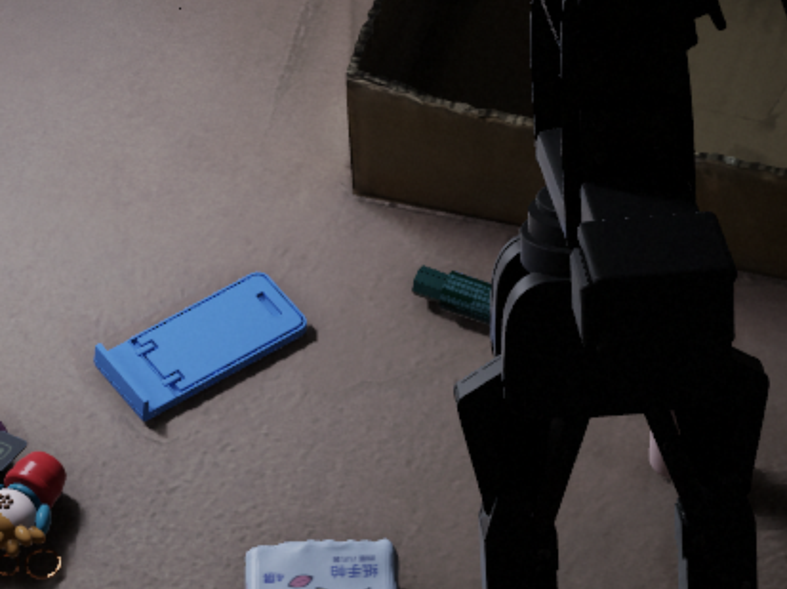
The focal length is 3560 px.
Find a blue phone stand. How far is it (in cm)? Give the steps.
Position in the image: (155, 370)
Edge pixels: (112, 386), (289, 298)
Span in the image = sqrt((289 - 112)**2 + (386 - 298)**2) = 198 px
Actual span ~ 8.1 cm
Distance = focal length * actual span / span in the image = 3560 * 8.1 / 198 = 145.6 cm
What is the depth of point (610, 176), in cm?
111.1
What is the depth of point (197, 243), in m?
1.45
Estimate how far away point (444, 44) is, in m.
1.51
